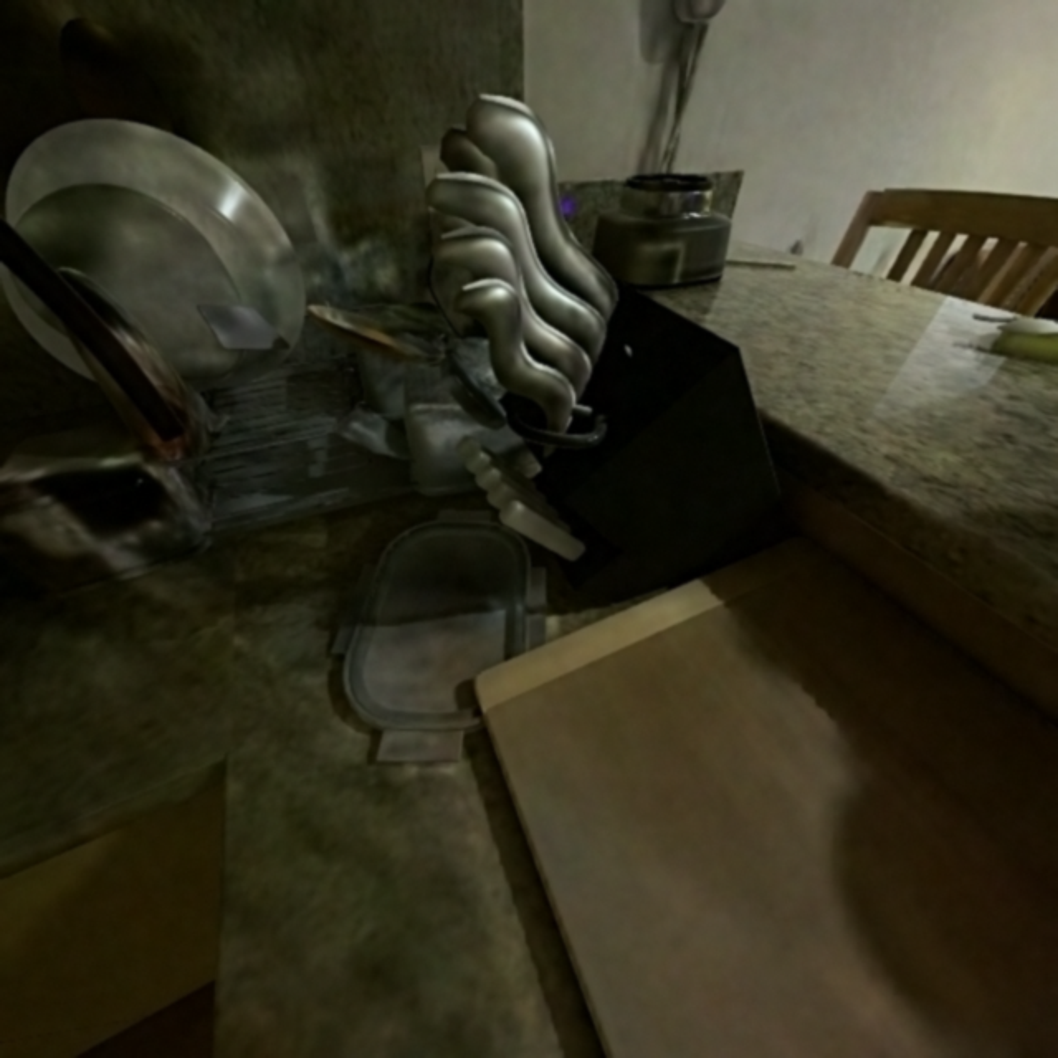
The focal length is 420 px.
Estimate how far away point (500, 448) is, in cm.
43.9
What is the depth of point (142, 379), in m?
0.326
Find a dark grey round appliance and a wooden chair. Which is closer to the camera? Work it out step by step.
Dark grey round appliance: pixel (632, 247), depth ≈ 58.1 cm
Wooden chair: pixel (1042, 227), depth ≈ 74.9 cm
Depths: 58.1 < 74.9
Closer to the camera: dark grey round appliance
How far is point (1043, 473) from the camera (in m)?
0.305
